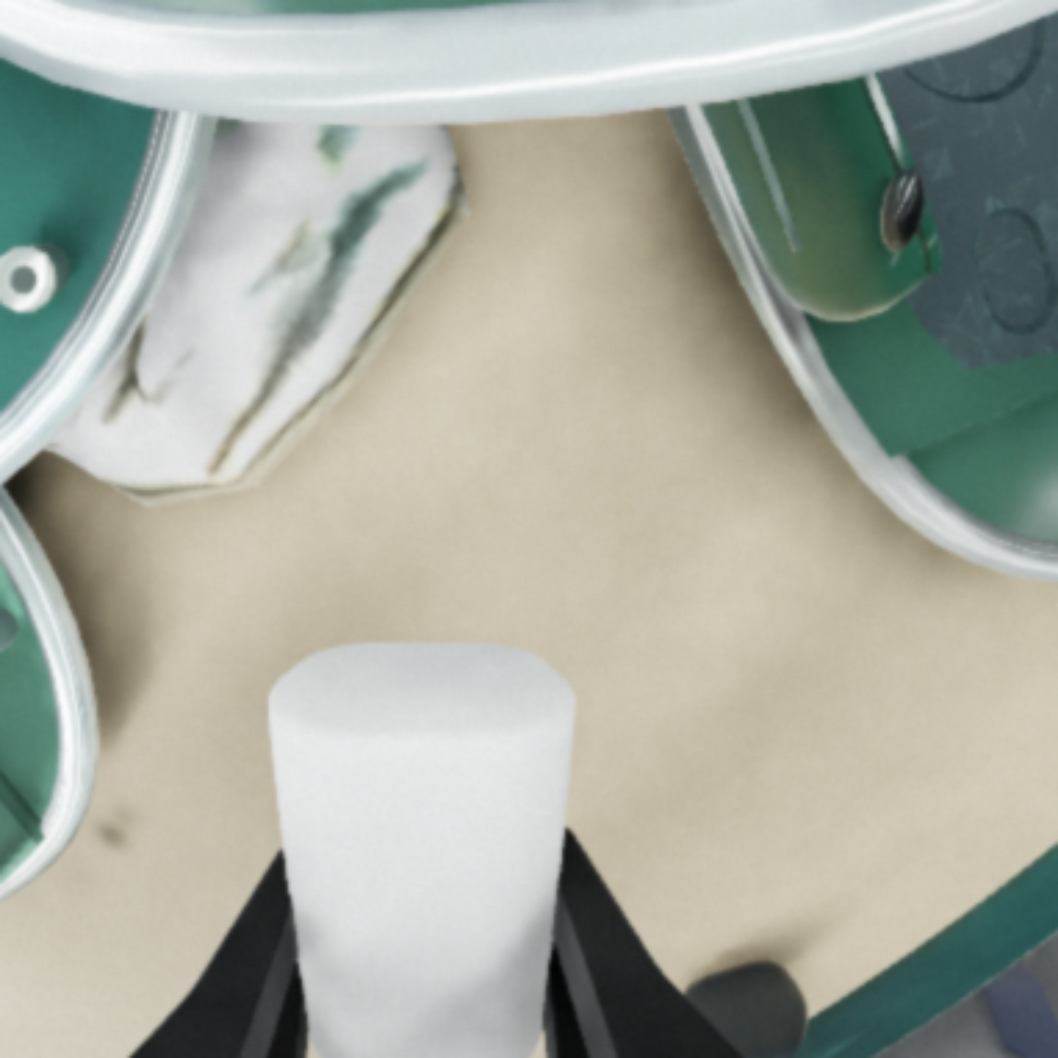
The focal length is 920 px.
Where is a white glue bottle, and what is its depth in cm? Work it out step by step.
Position in the image: (408, 992)
Opposite edges: (296, 926), (553, 926)
Size in pixels = 553 - 296 = 257 px
Actual size: about 3.1 cm
Depth = focal length * actual size / size in pixels = 920 * 3.1 / 257 = 11.1 cm
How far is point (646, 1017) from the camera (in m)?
0.081
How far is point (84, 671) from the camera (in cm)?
17.0
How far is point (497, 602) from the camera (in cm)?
19.3
